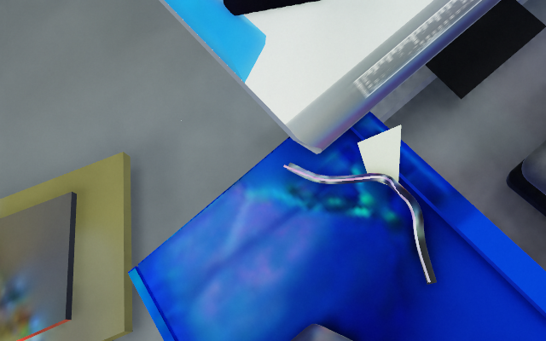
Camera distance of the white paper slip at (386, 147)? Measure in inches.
The white paper slip at (386, 147) sits about 19 in away.
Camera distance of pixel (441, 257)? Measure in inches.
Pixel (441, 257) sits about 18 in away.
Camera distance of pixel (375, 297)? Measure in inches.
Pixel (375, 297) sits about 18 in away.
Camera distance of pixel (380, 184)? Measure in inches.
Pixel (380, 184) sits about 19 in away.
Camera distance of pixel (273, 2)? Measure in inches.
Pixel (273, 2) sits about 22 in away.
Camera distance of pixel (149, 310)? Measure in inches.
Pixel (149, 310) sits about 20 in away.
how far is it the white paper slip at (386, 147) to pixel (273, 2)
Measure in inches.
Straight line: 10 in.
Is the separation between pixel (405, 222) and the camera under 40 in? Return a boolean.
True
